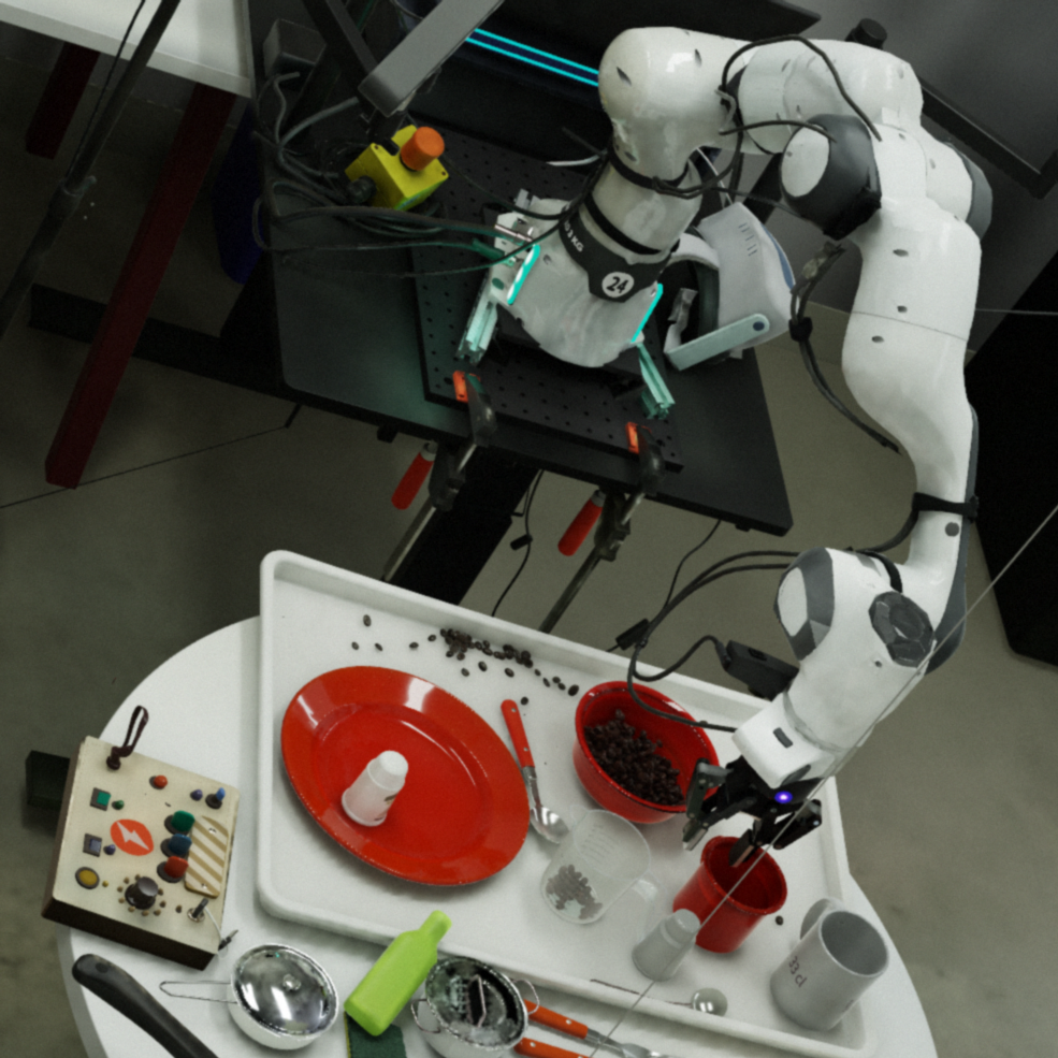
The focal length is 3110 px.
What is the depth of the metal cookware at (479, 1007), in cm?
277.7
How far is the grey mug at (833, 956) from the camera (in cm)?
301.1
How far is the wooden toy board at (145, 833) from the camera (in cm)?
275.5
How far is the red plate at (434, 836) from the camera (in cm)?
292.8
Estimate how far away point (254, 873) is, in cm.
279.7
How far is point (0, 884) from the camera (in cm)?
359.5
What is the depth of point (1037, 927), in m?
4.49
